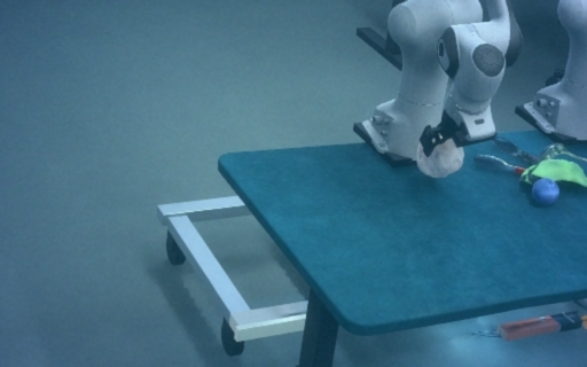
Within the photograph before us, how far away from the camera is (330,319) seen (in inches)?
99.76

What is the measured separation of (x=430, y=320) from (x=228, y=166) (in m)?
0.665

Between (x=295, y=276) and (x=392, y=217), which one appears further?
(x=295, y=276)

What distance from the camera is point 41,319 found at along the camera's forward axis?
3261 millimetres

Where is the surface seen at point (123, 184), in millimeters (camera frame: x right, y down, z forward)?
(-587, 2, 3989)

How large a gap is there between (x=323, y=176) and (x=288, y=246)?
0.332 m

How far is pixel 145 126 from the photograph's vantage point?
4393 millimetres

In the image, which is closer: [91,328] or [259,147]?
[91,328]

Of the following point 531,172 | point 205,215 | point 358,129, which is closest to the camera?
point 531,172

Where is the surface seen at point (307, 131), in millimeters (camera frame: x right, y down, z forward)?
(56, -204, 4527)

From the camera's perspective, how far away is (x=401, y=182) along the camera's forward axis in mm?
2692

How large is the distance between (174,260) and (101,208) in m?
0.425

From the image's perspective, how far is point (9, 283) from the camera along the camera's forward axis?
339.3cm

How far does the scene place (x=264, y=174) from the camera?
2646 mm

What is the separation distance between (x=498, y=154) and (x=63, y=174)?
1712mm

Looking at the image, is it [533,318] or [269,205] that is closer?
[269,205]

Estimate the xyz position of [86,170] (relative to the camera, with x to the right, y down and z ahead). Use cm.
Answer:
(-72.3, -4.6, 404.3)

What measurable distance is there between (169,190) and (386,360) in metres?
1.095

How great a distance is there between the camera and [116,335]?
323.8 cm

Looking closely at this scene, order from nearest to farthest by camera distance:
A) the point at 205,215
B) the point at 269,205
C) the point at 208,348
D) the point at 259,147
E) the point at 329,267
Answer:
the point at 329,267 → the point at 269,205 → the point at 208,348 → the point at 205,215 → the point at 259,147

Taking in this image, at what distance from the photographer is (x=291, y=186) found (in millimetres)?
2614

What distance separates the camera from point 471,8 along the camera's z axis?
2661 millimetres

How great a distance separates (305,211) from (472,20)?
603 millimetres
